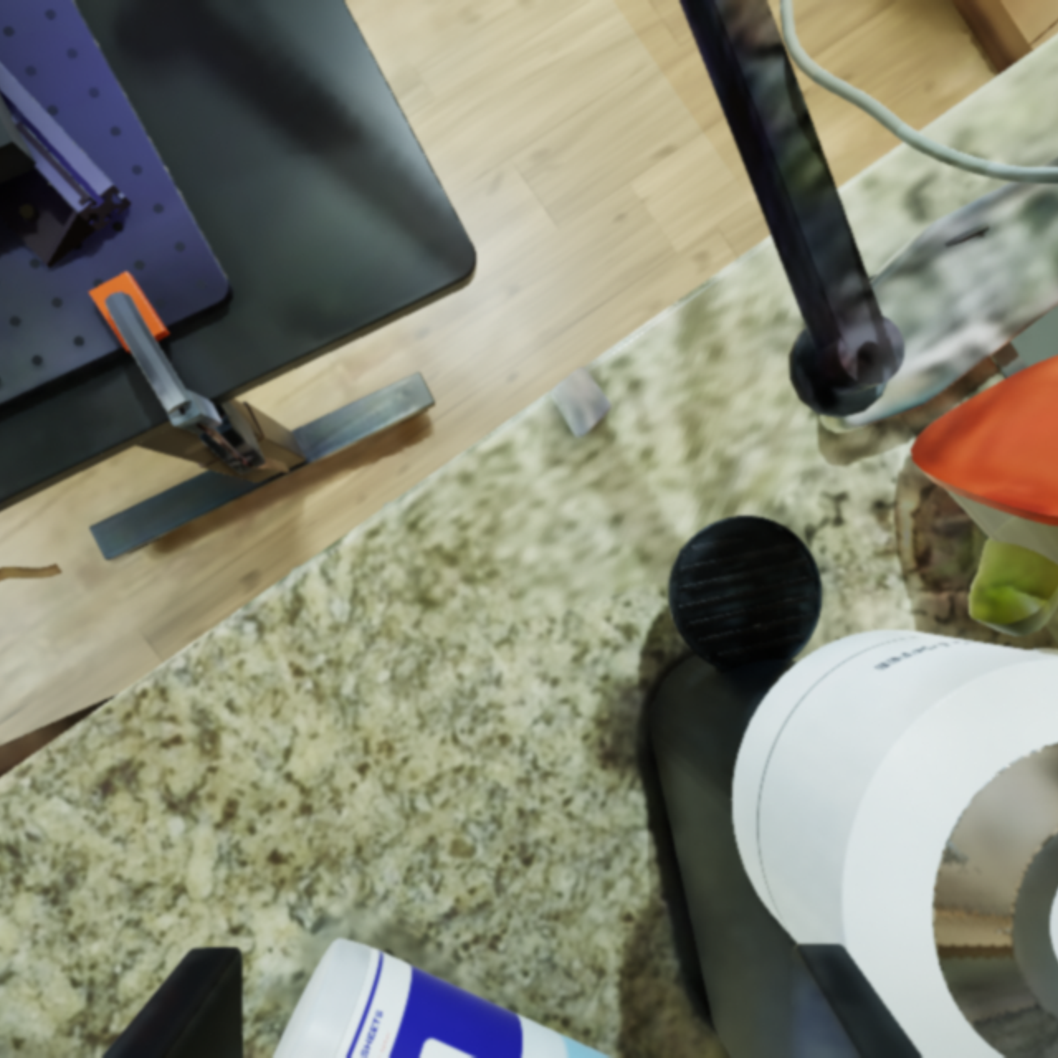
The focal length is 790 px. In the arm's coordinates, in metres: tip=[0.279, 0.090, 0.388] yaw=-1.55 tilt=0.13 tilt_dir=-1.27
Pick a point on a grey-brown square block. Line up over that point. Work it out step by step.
Grey-brown square block: pixel (577, 402)
Going straight down, the gripper lands at: (466, 652)
Offset right in the image ≈ 0.072 m
Offset up in the image ≈ 0.162 m
Image right, in the arm's axes = (cos(yaw), sin(yaw)) = (cos(-1.55), sin(-1.55)) = (0.021, -1.000)
Image up, in the arm's axes = (-sin(yaw), cos(yaw)) = (1.000, 0.021)
Move = offset right × image right + offset up × image up = 0.072 × (0.021, -1.000) + 0.162 × (1.000, 0.021) = (0.164, -0.069) m
Target = tip + move = (0.279, 0.090) + (0.164, -0.069) = (0.443, 0.021) m
Length of the move = √(0.164² + (-0.069)²) = 0.178 m
Lined up to begin with (within 0.02 m)? 0.178 ≥ 0.02, so no
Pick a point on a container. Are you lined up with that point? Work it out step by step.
Container: pixel (1000, 600)
Going straight down, the gripper lands at: (466, 652)
Offset right in the image ≈ 0.314 m
Offset up in the image ≈ 0.035 m
Image right, in the arm's axes = (cos(yaw), sin(yaw)) = (cos(-1.55), sin(-1.55)) = (0.021, -1.000)
Image up, in the arm's axes = (-sin(yaw), cos(yaw)) = (1.000, 0.021)
Move = offset right × image right + offset up × image up = 0.314 × (0.021, -1.000) + 0.035 × (1.000, 0.021) = (0.042, -0.313) m
Target = tip + move = (0.279, 0.090) + (0.042, -0.313) = (0.321, -0.223) m
Length of the move = √(0.042² + (-0.313)²) = 0.316 m
Lined up (within 0.02 m)? 0.316 ≥ 0.02, so no
